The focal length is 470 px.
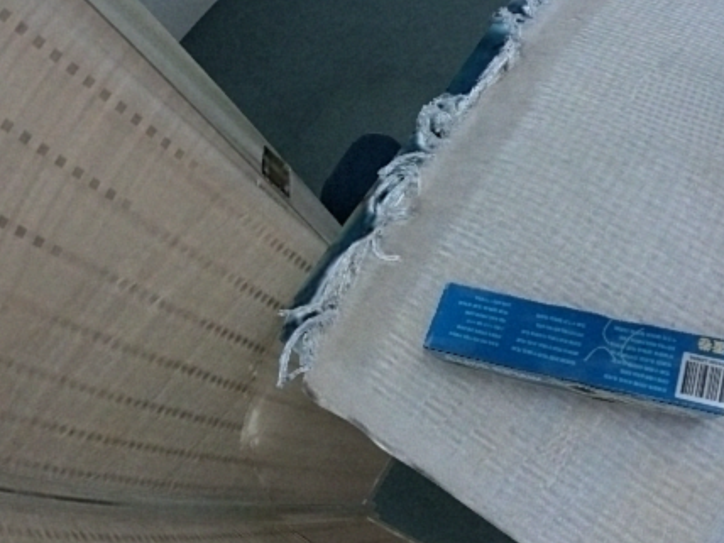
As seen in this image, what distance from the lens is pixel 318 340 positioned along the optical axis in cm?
41.2

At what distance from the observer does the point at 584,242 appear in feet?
1.108

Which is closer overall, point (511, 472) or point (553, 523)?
point (553, 523)

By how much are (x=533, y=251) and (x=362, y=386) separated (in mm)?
176

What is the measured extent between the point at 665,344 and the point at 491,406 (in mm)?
133

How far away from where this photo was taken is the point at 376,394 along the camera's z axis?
36.4 cm

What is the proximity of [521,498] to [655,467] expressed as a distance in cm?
9.5

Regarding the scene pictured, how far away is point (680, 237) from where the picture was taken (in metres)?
0.301

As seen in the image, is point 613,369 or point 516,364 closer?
point 613,369

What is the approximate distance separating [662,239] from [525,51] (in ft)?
0.846

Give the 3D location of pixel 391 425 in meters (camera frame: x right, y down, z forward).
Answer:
(0.023, 0.119, 0.347)

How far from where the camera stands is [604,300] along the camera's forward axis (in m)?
0.313

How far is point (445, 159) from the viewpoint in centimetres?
43.2

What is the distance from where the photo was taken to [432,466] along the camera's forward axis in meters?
0.320

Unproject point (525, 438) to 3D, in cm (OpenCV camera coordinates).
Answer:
(11.5, 11.5, 29.8)

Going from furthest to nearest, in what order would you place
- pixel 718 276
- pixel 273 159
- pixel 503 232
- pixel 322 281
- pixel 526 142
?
pixel 273 159 → pixel 322 281 → pixel 526 142 → pixel 503 232 → pixel 718 276

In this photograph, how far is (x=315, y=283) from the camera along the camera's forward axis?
1.459 ft
